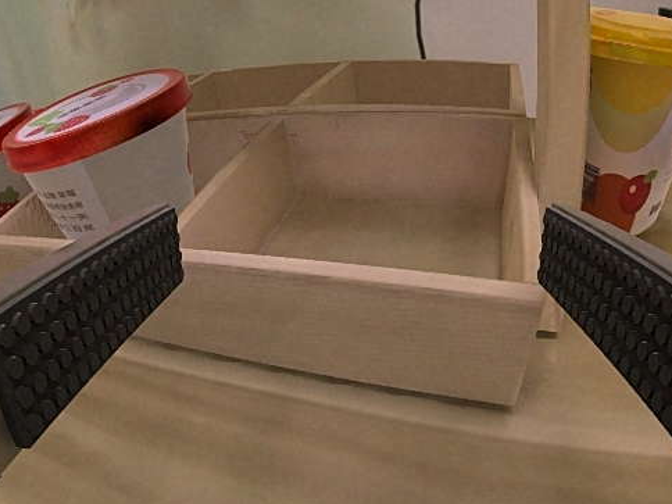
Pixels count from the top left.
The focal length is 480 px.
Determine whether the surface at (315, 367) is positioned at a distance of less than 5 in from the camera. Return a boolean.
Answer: false
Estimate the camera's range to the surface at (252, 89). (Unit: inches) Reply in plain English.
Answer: The surface at (252, 89) has a depth from the camera of 16.2 in.
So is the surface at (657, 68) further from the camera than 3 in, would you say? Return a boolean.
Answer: true
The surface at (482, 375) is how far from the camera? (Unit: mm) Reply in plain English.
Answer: The surface at (482, 375) has a depth from the camera of 149 mm.
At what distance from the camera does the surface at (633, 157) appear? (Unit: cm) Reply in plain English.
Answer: The camera is separated from the surface at (633, 157) by 19.2 cm.
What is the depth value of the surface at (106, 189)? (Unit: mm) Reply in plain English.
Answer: The range from the camera to the surface at (106, 189) is 198 mm.
